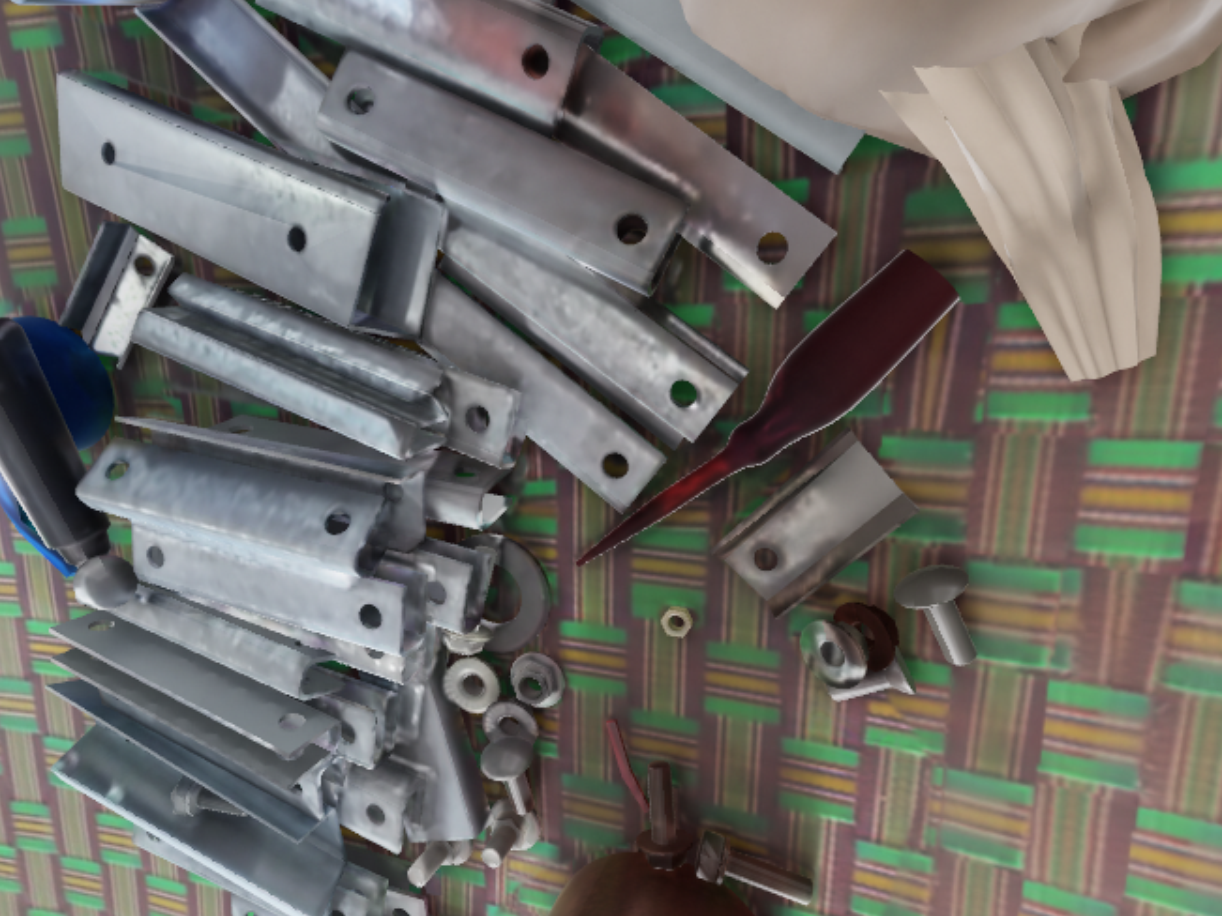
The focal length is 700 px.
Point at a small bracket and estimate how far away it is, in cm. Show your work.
Position in the image: (791, 522)
Edges: (750, 585), (882, 469)
Span in the image = √((882 − 750)² + (585 − 469)²) = 176 px
Physical span ≈ 6.6 cm
Distance = focal length × physical span / span in the image = 700 × 6.6 / 176 = 26.2 cm
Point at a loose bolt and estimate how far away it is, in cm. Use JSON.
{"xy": [661, 839], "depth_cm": 30.2}
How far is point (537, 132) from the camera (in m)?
0.26
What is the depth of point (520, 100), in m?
0.25
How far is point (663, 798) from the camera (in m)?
0.30
